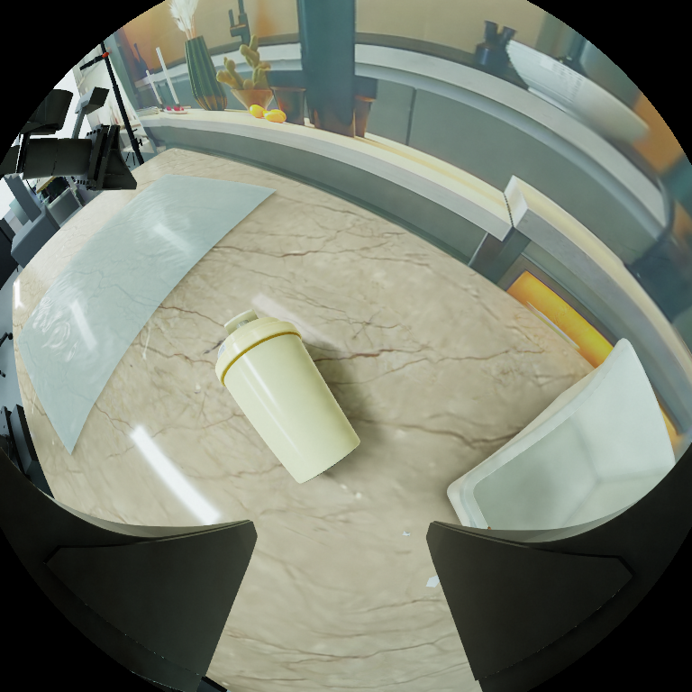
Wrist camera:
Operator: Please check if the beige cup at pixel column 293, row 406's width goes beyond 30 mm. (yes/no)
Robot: Yes.
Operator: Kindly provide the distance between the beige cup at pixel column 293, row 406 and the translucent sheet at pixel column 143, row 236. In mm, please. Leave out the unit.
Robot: 470
